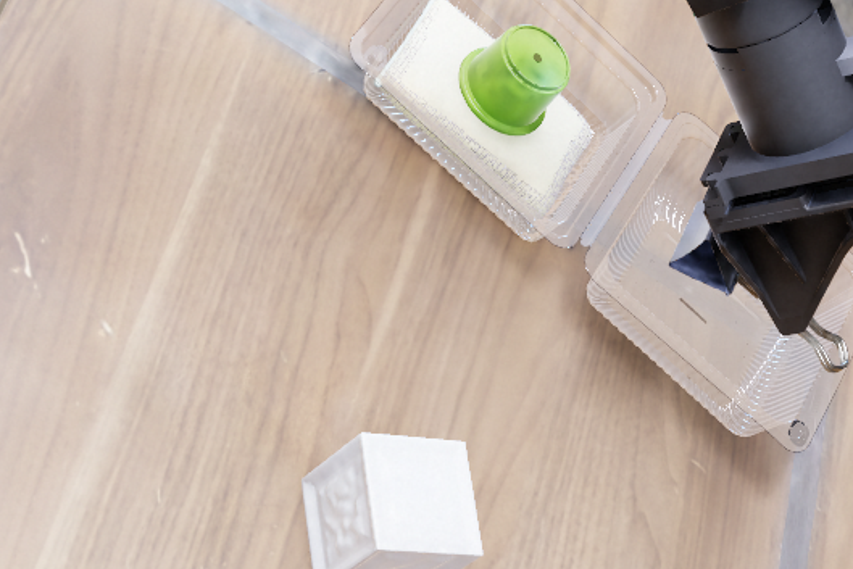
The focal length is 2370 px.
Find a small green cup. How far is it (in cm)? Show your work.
Position in the image: (521, 99)
Opposite edges: (475, 117), (554, 38)
Size in the image = sqrt((554 - 475)^2 + (117 - 38)^2) = 112 px
Actual size ≈ 5.5 cm
Depth = focal length * actual size / size in the image = 2370 * 5.5 / 112 = 116.4 cm
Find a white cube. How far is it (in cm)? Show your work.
Position in the image: (420, 524)
Opposite edges: (306, 525), (473, 504)
Size in the image = sqrt((473 - 306)^2 + (525 - 504)^2) = 168 px
Actual size ≈ 7.4 cm
Depth = focal length * actual size / size in the image = 2370 * 7.4 / 168 = 104.4 cm
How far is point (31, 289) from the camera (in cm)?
99.9
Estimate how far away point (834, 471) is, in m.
1.23
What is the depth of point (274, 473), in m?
1.03
